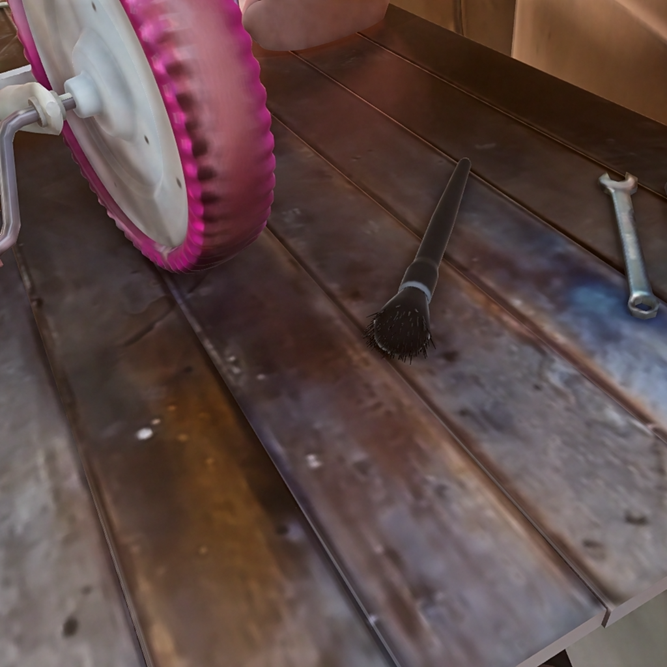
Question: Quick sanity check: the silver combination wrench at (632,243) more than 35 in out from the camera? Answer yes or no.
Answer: no

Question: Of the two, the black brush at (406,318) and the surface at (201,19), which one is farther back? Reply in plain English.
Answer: the black brush at (406,318)

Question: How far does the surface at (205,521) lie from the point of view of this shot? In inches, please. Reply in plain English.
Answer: 11.8 in, roughly.

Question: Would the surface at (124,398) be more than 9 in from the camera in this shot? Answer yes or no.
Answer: yes

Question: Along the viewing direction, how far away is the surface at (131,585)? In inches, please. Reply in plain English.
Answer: I'd say 11.1 in.

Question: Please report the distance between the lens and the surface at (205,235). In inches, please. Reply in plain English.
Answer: It's roughly 13.7 in from the lens.

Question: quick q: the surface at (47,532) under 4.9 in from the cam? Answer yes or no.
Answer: no

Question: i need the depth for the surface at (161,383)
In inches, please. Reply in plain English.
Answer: About 14.4 in from the camera.

